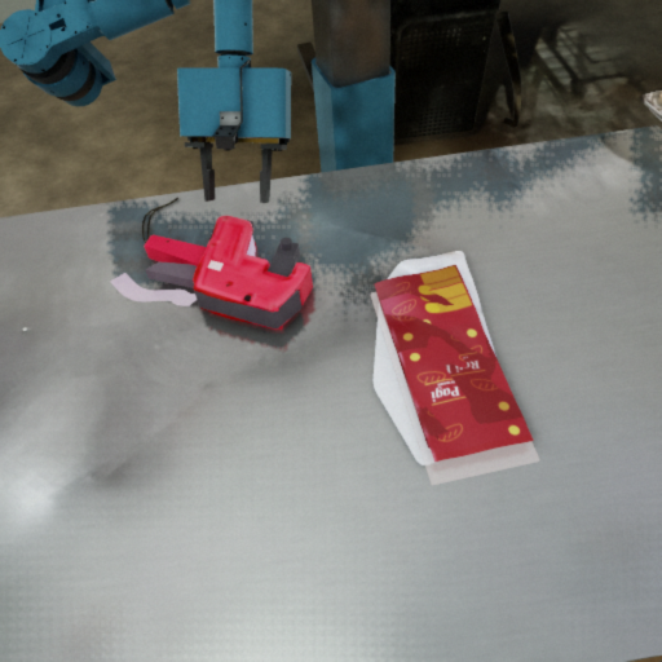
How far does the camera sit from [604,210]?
88.4 centimetres

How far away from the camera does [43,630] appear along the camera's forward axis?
22.75 inches

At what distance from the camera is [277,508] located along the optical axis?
637 mm

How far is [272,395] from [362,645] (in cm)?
28.5

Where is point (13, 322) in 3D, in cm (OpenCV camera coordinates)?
(-41.9, -1.1, 82.0)

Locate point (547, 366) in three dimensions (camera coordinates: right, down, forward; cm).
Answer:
(25.3, 4.2, 72.5)

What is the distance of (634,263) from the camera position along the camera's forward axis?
2.682ft

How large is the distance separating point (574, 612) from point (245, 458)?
1.158 feet

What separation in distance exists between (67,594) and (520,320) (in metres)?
0.58

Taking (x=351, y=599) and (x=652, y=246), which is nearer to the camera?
(x=351, y=599)

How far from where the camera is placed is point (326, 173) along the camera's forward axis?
3.197 ft

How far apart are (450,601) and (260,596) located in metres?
0.18

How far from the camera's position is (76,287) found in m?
0.85

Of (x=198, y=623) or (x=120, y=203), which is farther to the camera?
(x=120, y=203)

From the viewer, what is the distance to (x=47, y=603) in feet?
1.95

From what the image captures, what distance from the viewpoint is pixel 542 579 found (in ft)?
1.90

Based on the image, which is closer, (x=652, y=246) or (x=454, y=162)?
(x=652, y=246)
